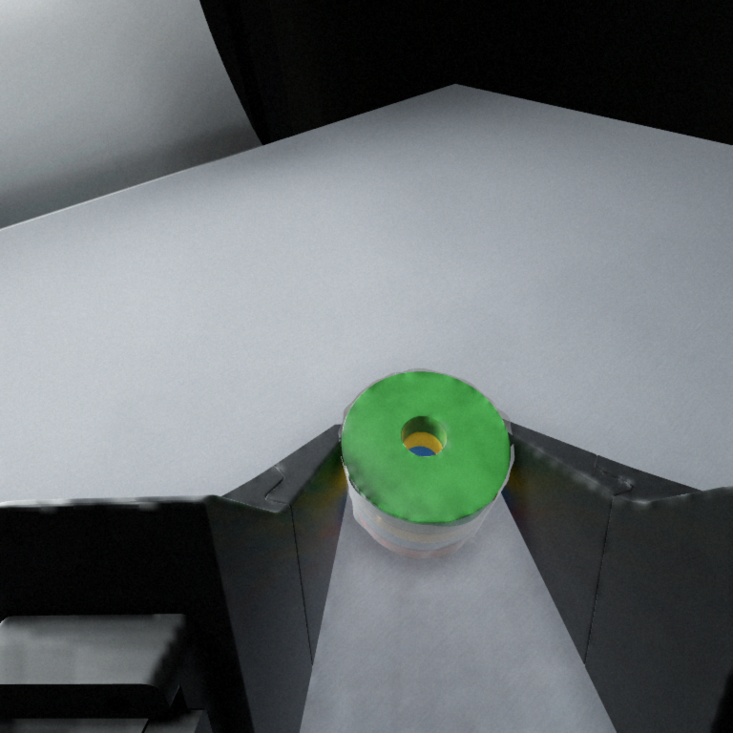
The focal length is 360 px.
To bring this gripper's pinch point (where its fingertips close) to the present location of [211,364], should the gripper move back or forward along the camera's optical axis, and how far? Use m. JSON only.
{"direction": "forward", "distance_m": 0.073}

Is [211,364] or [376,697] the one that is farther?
[211,364]

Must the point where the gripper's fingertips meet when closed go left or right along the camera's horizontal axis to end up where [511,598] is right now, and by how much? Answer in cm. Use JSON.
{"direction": "right", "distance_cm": 3.2}

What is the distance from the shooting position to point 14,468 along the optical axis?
0.152 meters

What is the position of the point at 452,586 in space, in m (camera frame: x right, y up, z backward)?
(0.028, -0.072, -0.116)

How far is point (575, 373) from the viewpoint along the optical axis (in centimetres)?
16.7

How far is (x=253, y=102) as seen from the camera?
412 mm

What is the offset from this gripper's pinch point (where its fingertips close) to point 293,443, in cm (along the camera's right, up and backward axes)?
(-4.5, -1.0, -4.2)

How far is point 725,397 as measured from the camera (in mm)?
154

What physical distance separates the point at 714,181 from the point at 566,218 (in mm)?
132

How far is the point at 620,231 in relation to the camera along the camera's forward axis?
0.781ft

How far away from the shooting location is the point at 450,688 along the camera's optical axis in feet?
0.329

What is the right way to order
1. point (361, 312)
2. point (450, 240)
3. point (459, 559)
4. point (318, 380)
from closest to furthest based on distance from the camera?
point (459, 559) → point (318, 380) → point (361, 312) → point (450, 240)

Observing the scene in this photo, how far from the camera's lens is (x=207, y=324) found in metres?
0.204

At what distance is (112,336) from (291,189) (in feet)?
0.622

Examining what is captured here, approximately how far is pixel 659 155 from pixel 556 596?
39.2 cm

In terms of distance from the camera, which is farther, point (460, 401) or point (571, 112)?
point (571, 112)

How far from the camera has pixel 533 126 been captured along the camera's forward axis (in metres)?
0.368

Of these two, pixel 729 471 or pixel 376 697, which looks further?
pixel 729 471

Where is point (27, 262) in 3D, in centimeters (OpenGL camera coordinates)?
(-24.5, 7.5, -25.7)

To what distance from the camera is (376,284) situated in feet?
0.713

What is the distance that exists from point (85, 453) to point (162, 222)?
0.666ft

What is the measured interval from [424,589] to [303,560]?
0.070 m

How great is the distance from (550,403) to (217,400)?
6.01 inches

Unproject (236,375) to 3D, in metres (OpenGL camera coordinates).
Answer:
(-0.065, -0.005, -0.178)

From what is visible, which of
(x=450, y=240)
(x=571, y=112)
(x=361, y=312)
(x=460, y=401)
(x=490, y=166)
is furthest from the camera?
(x=571, y=112)

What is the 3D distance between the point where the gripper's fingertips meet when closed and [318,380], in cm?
7.4
